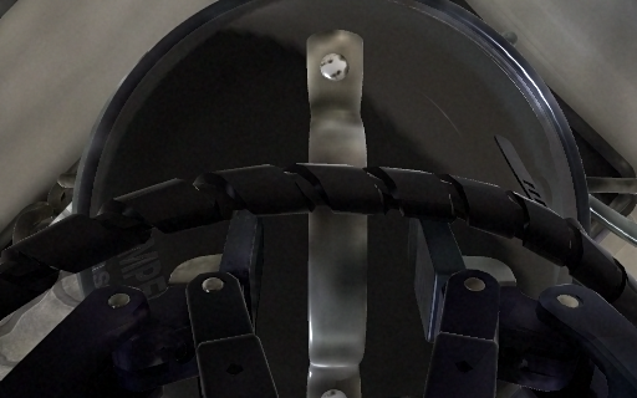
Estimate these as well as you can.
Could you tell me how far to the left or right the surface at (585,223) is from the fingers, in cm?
Seen from the wrist camera, the surface at (585,223) is offset from the fingertips by 8.0 centimetres right.

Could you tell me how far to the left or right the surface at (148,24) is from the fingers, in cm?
Seen from the wrist camera, the surface at (148,24) is offset from the fingertips by 9.3 centimetres left.

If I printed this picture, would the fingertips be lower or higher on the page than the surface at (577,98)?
The fingertips are lower in the picture.

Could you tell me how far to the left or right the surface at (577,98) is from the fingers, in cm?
Seen from the wrist camera, the surface at (577,98) is offset from the fingertips by 12.9 centimetres right.

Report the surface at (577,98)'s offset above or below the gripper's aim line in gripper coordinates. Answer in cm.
The gripper's vertical error to the surface at (577,98), expressed in its own frame, is 2.4 centimetres down.

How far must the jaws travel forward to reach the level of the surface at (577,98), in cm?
Depth-wise, along the approach, the surface at (577,98) lies in front of the fingers by 15.8 centimetres.

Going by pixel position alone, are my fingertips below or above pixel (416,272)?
In the image, the fingertips are above pixel (416,272).

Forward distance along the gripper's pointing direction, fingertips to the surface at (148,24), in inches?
The remaining forward travel before the fingers are even with the surface at (148,24) is 7.0 inches.

